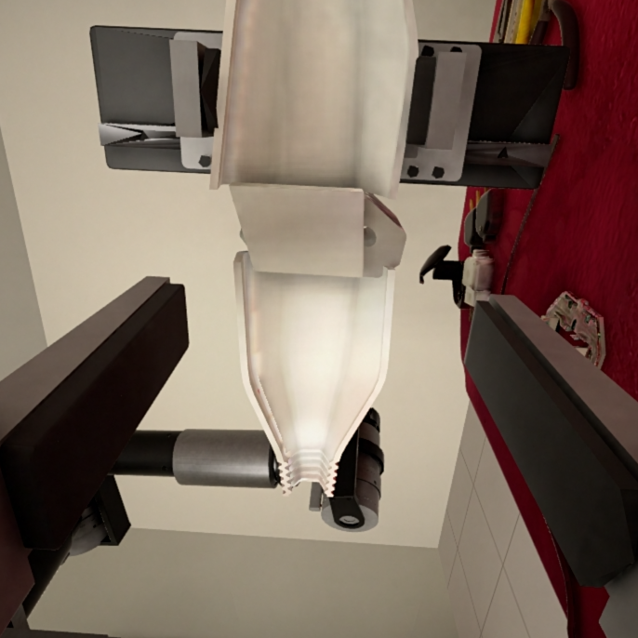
- the black opened plug shell @ x=446, y=271 z distance from camera: 48.0 cm
- real distance the surface at x=355, y=483 to the black opened plug shell @ x=446, y=271: 23.3 cm
- true distance the surface at x=633, y=298 to the white plug adapter @ x=477, y=285: 19.5 cm
- nearer of the white plug housing @ x=310, y=119 and the thin dark curved strip @ x=569, y=627: the white plug housing
- 3D dist the thin dark curved strip @ x=569, y=627 to the white plug housing @ x=310, y=119: 30.2 cm
- the white plug adapter @ x=477, y=285 z distance from camera: 42.3 cm
- nearest pick (the surface at x=273, y=111, the surface at x=633, y=298): the surface at x=273, y=111
- nearest to cam (the surface at x=473, y=219|the surface at x=236, y=193): the surface at x=236, y=193
